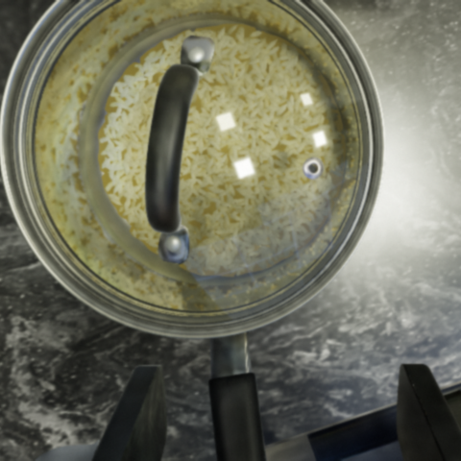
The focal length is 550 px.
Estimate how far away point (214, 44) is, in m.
0.23
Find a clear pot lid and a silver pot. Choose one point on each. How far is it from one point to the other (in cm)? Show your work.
Clear pot lid: pixel (114, 154), depth ~ 23.9 cm
Silver pot: pixel (236, 436), depth ~ 25.4 cm
Gap in the image plane ~ 13.9 cm
Depth gap = 25.4 - 23.9 = 1.5 cm
Total distance = sqrt(gap in the image plane**2 + depth gap**2) = sqrt(13.9**2 + 1.5**2) = 14.0 cm
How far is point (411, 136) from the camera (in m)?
0.34
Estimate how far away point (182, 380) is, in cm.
36.5
